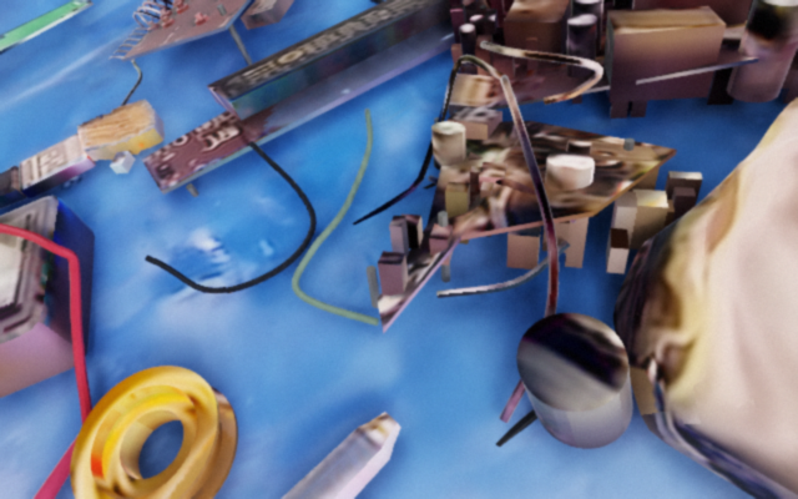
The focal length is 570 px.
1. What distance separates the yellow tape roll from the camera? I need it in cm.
about 16.0 cm
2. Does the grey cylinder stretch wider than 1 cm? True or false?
true
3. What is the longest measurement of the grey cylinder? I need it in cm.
about 3.5 cm
